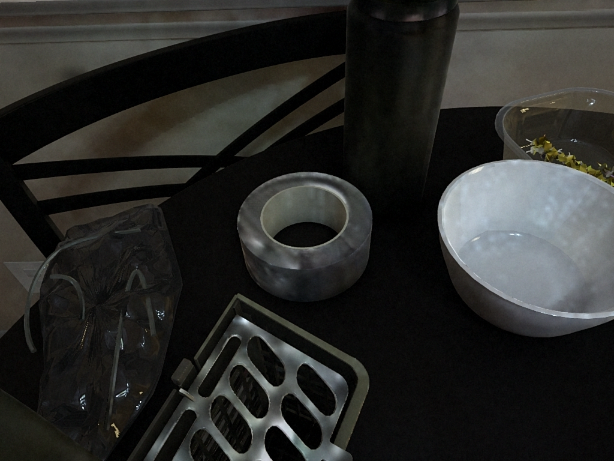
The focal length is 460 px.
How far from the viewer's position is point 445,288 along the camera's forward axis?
1.356 feet

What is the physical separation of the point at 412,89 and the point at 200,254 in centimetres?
24.9

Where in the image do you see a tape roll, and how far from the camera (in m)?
(318, 263), 0.375 m

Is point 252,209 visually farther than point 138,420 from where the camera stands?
Yes

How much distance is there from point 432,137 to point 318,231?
14.2 cm

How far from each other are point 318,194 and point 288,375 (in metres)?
0.248

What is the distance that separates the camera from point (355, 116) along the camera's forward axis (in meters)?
0.395

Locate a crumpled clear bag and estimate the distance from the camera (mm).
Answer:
(127, 303), 370 mm

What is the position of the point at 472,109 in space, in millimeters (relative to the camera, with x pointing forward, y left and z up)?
(597, -216, 158)

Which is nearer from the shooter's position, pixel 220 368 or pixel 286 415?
pixel 220 368

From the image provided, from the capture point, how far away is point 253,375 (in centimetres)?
21.2

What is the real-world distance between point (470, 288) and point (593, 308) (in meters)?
0.116

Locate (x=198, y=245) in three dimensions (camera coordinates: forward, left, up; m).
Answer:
(0.460, 0.110, -0.015)

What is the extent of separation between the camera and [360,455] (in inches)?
12.70

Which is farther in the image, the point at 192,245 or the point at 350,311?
the point at 192,245

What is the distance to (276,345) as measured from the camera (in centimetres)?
22.2

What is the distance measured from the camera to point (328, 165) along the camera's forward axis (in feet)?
1.753

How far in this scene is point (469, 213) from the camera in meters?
0.423

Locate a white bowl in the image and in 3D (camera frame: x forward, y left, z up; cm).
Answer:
[491, 219], at (43.5, -17.6, 1.1)

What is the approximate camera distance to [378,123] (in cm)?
38.3

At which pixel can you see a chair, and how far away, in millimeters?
[136, 74], 498 millimeters
